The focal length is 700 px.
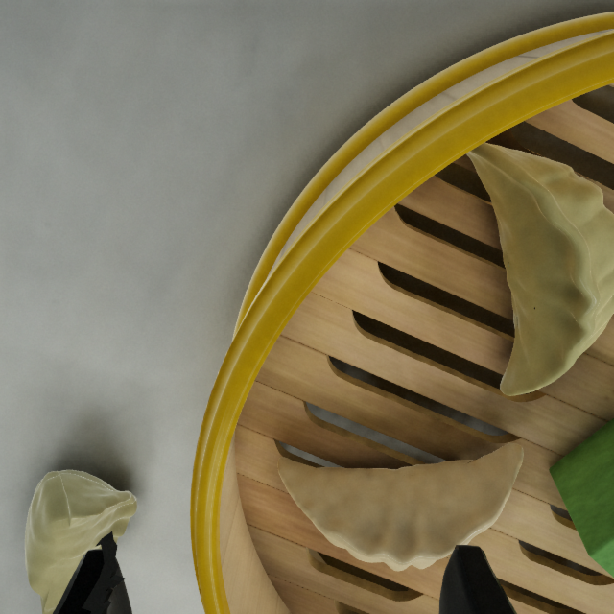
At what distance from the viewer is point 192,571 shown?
9.10 inches

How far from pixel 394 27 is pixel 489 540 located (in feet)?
0.446

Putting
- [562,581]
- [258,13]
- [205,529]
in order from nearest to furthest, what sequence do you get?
[205,529] < [258,13] < [562,581]

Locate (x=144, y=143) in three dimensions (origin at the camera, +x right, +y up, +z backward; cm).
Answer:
(-4.2, 4.3, -18.2)

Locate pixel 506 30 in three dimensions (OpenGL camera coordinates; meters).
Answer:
(0.048, 0.067, -0.168)

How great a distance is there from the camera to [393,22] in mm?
168

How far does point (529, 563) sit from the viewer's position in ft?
0.629

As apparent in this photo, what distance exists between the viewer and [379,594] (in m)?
0.198

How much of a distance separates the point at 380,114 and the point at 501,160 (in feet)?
0.141

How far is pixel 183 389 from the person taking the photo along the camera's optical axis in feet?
0.680

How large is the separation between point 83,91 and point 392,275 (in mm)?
94

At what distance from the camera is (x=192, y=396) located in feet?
0.682

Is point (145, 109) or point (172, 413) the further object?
point (172, 413)

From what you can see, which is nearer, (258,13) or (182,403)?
(258,13)

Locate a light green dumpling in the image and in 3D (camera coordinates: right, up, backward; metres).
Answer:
[560,219], at (0.047, 0.016, -0.129)

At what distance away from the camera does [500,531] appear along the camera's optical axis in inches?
7.41

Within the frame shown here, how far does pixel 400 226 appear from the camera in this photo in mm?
160

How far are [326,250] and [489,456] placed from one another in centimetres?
8.1

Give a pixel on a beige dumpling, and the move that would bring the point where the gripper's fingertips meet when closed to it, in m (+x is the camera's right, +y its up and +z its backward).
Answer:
(360,510), offset (0.016, -0.003, -0.050)
